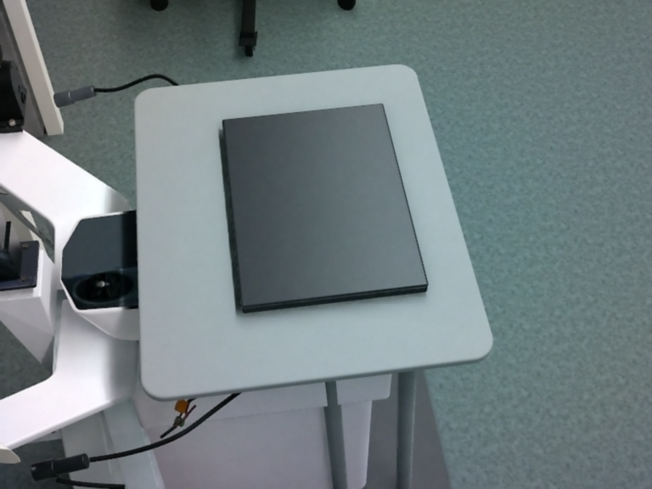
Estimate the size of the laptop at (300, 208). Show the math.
True size ≈ 22.9 cm
Opposite edges: (231, 216), (406, 197)
Size in the image = √((406 - 231)² + (216 - 197)²) = 176 px
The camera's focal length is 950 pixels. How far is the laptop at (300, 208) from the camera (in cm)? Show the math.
Depth = focal length · true size / size in the image = 950 · 22.9 / 176 = 123.6 cm
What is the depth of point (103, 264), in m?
1.28
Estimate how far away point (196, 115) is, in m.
1.37
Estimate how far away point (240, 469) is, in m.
1.53
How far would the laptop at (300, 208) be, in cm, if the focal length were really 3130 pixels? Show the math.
Depth = focal length · true size / size in the image = 3130 · 22.9 / 176 = 407.3 cm
